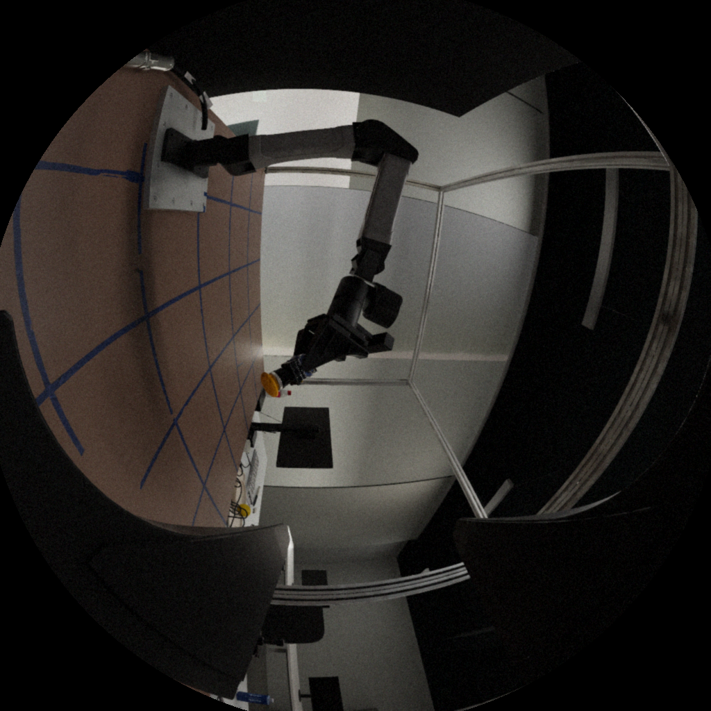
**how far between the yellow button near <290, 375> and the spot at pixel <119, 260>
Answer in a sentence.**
The distance from the yellow button near <290, 375> to the spot at pixel <119, 260> is 33.1 cm.

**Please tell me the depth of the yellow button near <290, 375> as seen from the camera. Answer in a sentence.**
In camera coordinates, the yellow button near <290, 375> has a depth of 35.5 cm.

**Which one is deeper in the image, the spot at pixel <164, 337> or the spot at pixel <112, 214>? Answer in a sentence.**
Out of the spot at pixel <112, 214> and the spot at pixel <164, 337>, the one further from the camera is the spot at pixel <164, 337>.

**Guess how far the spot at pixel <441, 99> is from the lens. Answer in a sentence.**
From the lens, the spot at pixel <441, 99> is about 76.8 cm away.

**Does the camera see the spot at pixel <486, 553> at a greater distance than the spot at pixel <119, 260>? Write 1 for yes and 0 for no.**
0

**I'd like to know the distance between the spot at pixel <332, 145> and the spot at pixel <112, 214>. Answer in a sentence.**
As the crow flies, the spot at pixel <332, 145> to the spot at pixel <112, 214> is 38.6 cm.

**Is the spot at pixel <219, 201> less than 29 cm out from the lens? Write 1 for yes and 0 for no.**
0

